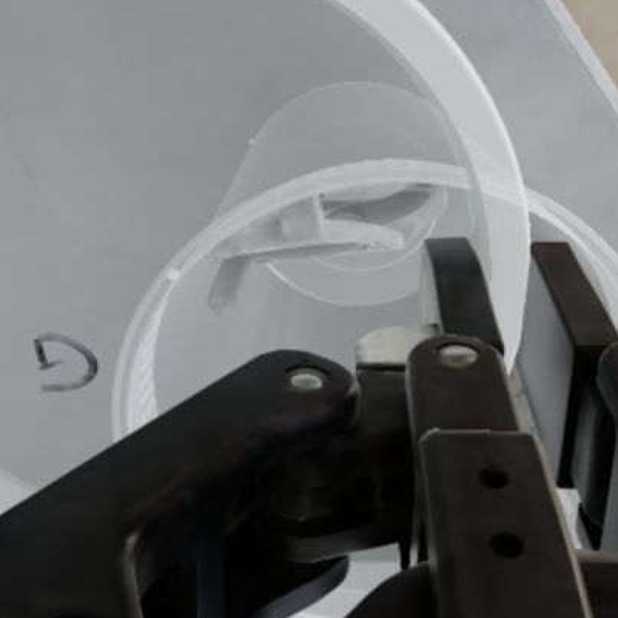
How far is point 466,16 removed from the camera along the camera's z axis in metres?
0.314

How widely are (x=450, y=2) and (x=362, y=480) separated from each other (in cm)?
22.7

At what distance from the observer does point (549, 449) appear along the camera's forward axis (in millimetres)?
144

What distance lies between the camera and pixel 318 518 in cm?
12.4

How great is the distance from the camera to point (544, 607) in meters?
0.080

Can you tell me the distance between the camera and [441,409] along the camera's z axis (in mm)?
111

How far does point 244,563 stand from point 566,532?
0.047 metres

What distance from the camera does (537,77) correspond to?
323mm

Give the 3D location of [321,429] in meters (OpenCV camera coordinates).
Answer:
(0.001, 0.013, 0.113)

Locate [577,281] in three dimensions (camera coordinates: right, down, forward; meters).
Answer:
(0.039, -0.004, 0.149)

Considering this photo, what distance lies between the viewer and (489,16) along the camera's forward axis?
1.032 ft

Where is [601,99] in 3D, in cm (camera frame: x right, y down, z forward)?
(9.5, -6.8, 32.7)

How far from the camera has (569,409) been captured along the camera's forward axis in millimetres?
134

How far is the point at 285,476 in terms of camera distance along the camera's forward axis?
0.117 metres
